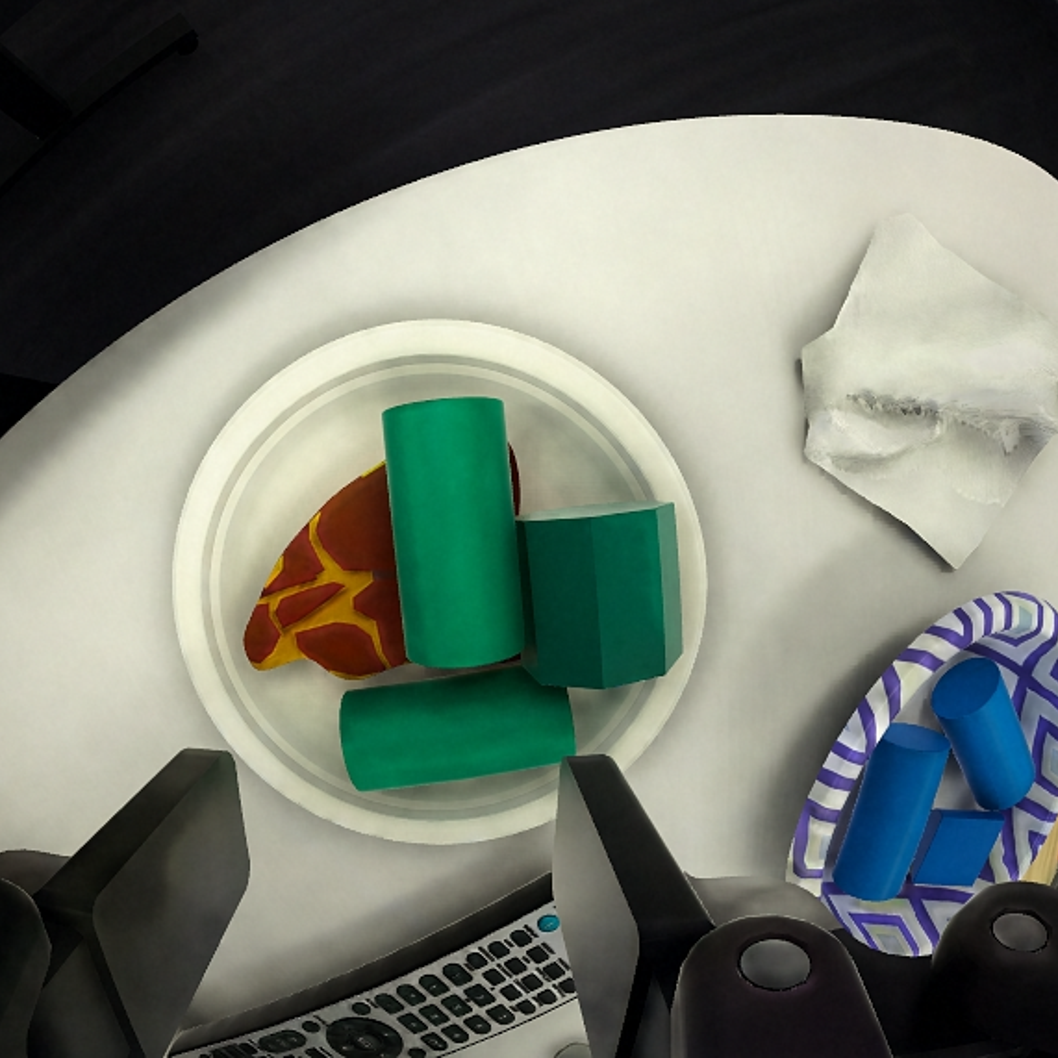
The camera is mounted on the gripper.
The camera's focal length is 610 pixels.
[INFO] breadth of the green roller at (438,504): 2.8 centimetres
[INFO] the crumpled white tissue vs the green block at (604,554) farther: The crumpled white tissue
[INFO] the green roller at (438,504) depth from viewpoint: 13.3 centimetres
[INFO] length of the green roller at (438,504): 5.9 centimetres
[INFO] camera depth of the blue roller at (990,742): 14.5 centimetres
